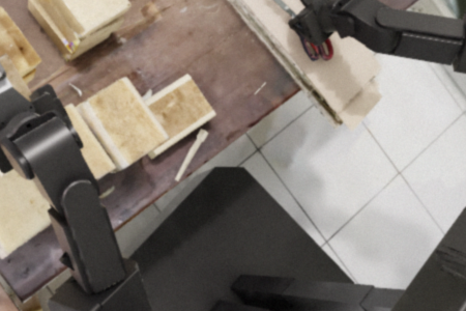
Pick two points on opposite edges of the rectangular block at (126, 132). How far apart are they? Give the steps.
Actual span ≈ 12.5 cm
Edge pixels: (99, 91), (142, 156)
Apparent span = sqrt((142 - 99)^2 + (156 - 91)^2) = 78 px
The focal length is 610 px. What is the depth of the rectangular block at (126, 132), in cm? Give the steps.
Distance from the camera = focal length * actual span / apparent span = 610 * 12.5 / 78 = 97.8 cm
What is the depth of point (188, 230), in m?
1.713
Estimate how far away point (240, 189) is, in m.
1.784
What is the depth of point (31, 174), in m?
0.700
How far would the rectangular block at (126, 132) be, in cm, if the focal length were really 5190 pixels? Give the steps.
Distance from the camera = focal length * actual span / apparent span = 5190 * 12.5 / 78 = 831.7 cm
